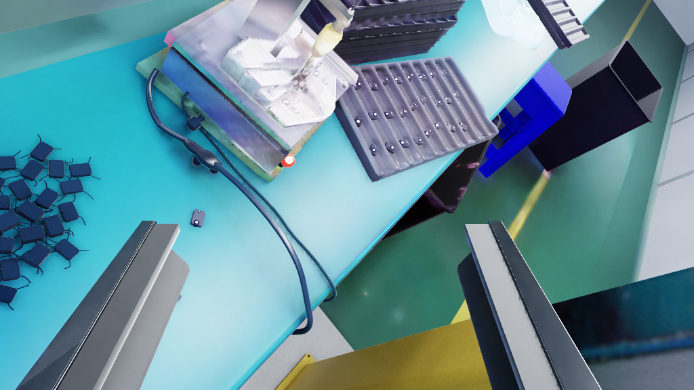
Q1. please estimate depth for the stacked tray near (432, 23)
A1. 824 millimeters

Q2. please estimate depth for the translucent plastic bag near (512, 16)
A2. 1175 millimeters

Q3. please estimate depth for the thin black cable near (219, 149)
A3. 561 millimeters

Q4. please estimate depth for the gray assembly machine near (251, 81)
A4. 512 millimeters

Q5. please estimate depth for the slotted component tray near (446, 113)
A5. 862 millimeters

